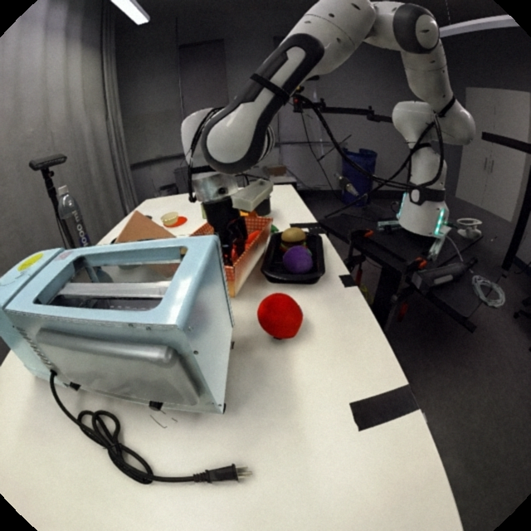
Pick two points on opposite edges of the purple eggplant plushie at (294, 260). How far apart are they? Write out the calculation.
True size ≈ 6.8 cm
Edge pixels: (283, 260), (311, 260)
Apparent size = 311 - 283 = 28 px
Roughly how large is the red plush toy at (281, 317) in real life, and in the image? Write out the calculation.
True size ≈ 8.1 cm
Edge pixels: (263, 299), (296, 332)
Apparent size = √((296 - 263)² + (332 - 299)²) = 47 px
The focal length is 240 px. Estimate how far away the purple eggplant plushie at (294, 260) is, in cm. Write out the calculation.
Depth = focal length × true size / apparent size = 240 × 6.8 / 28 = 58.3 cm
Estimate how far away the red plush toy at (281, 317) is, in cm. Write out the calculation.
Depth = focal length × true size / apparent size = 240 × 8.1 / 47 = 41.4 cm
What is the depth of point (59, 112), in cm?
92.0
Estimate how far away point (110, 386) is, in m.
0.222
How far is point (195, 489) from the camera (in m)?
0.203
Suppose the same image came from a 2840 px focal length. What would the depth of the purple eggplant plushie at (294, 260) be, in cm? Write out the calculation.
Depth = focal length × true size / apparent size = 2840 × 6.8 / 28 = 689.7 cm
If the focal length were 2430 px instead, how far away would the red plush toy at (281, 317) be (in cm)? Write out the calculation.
Depth = focal length × true size / apparent size = 2430 × 8.1 / 47 = 418.8 cm
